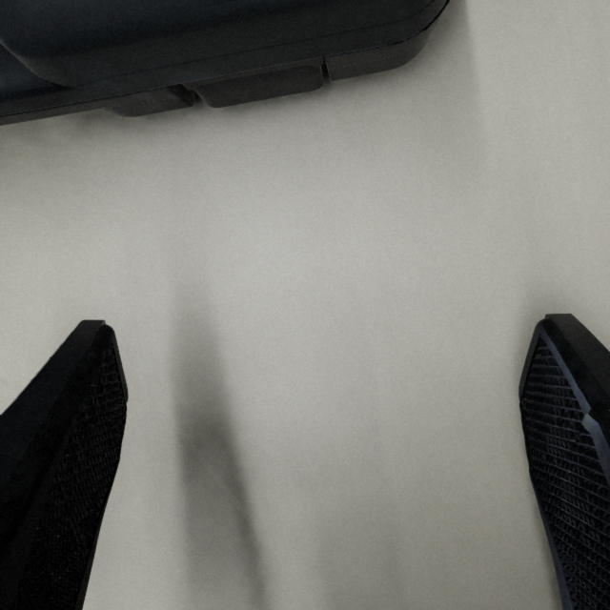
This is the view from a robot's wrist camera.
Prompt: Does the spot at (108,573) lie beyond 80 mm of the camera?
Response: yep

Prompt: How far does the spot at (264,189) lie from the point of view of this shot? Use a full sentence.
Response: The spot at (264,189) is at a depth of 165 mm.

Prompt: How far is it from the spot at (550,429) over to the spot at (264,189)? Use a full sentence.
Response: The spot at (264,189) lies at a distance from the spot at (550,429) of about 87 mm.

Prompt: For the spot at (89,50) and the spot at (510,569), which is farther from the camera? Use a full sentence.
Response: Out of the spot at (89,50) and the spot at (510,569), the one further from the camera is the spot at (510,569).

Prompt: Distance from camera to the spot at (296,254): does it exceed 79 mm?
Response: yep

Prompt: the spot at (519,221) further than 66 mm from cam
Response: yep

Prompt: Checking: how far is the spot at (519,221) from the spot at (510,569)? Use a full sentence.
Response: The 3D distance between the spot at (519,221) and the spot at (510,569) comes to 84 mm.

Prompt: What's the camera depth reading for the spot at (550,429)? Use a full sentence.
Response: The spot at (550,429) sits 115 mm from the camera.

